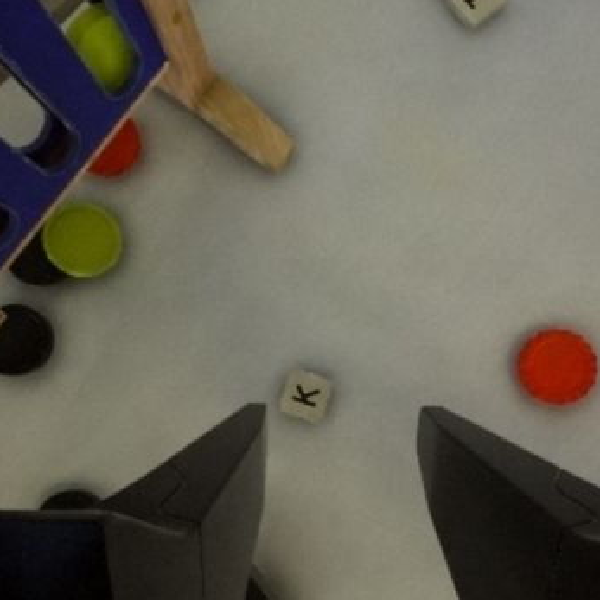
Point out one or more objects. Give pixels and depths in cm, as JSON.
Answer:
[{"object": "red disc", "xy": [562, 355], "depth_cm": 22.6}, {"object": "yellow-green chip", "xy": [94, 246], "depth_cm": 24.3}]

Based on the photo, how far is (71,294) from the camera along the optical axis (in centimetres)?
24.9

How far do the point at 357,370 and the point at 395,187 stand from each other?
0.277 feet

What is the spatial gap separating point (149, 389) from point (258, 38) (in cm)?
17.1

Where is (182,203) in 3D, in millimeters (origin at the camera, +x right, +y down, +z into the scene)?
(-54, -44, 254)

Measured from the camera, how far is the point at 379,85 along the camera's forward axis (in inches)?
10.17

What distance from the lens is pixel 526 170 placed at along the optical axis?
247 millimetres

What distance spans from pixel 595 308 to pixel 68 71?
220 millimetres

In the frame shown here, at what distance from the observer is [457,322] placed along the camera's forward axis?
23.6 centimetres

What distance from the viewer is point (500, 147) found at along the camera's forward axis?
24.9cm

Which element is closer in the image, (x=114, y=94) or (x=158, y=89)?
(x=114, y=94)

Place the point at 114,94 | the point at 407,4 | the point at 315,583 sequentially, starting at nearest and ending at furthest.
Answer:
the point at 114,94 < the point at 315,583 < the point at 407,4

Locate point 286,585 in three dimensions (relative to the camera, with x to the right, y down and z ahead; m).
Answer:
(-0.006, 0.123, 0.220)

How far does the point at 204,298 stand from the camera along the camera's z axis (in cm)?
24.5

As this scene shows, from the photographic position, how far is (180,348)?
0.241 metres

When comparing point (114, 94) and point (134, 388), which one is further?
point (134, 388)

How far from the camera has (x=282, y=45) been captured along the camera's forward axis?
26.5 centimetres

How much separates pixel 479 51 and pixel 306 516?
223 millimetres
